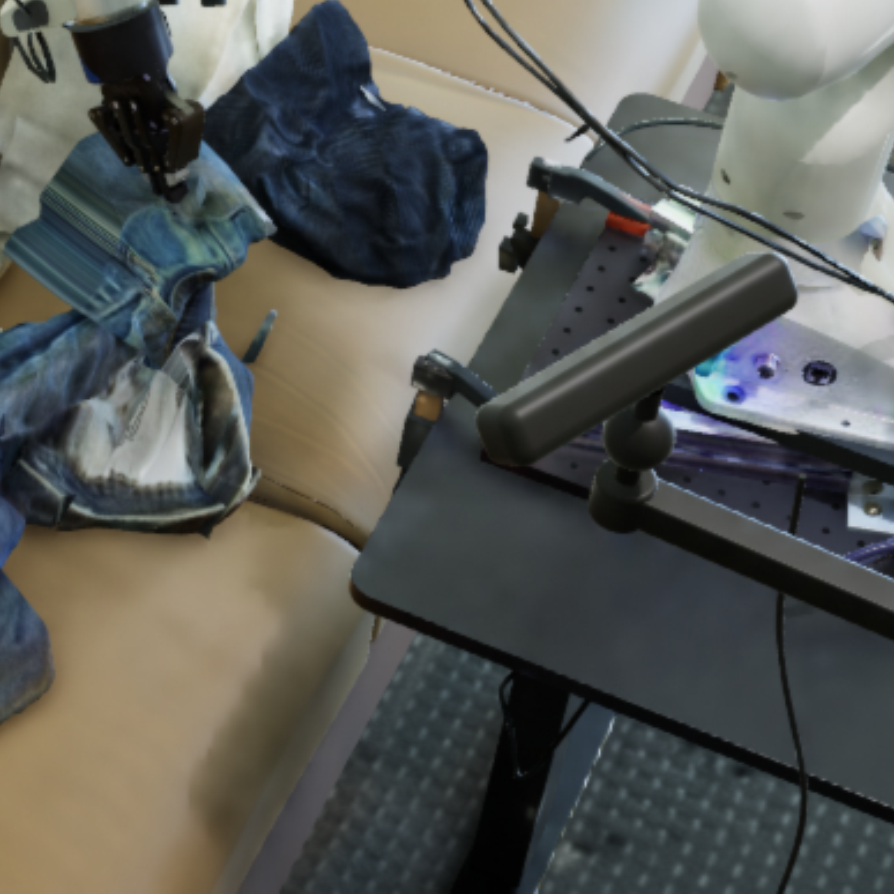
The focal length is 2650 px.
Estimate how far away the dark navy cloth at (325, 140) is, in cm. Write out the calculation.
Actual size ≈ 26.0 cm
Edge pixels: (249, 68), (454, 263)
Apparent size = √((454 − 249)² + (263 − 68)²) = 283 px
Depth = focal length × actual size / apparent size = 2650 × 26.0 / 283 = 243.5 cm
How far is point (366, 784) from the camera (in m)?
2.592
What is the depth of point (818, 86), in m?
1.619
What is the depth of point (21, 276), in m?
2.466
